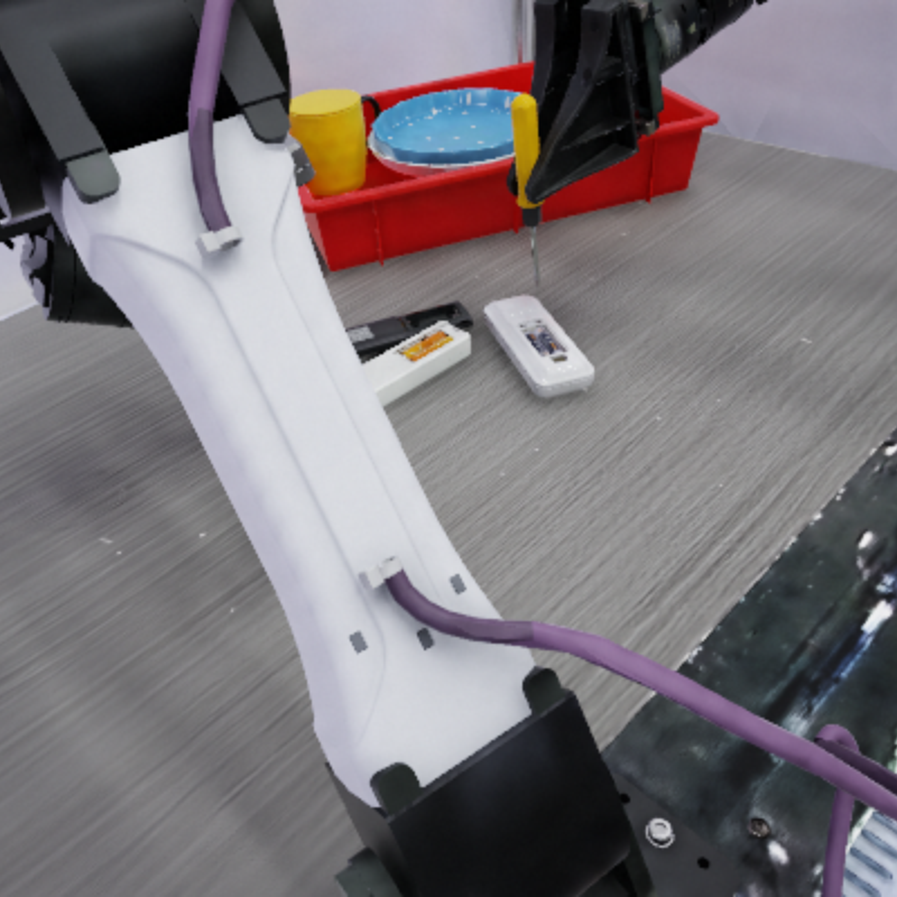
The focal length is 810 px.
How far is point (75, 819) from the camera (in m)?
0.408
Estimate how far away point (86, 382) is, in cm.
71.3
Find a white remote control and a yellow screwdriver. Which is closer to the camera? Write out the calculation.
White remote control: at (389, 377), depth ≈ 63.5 cm
Yellow screwdriver: at (521, 133), depth ≈ 53.2 cm
Comparison: 53.2 < 63.5
Closer: yellow screwdriver
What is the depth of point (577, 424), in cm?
60.2
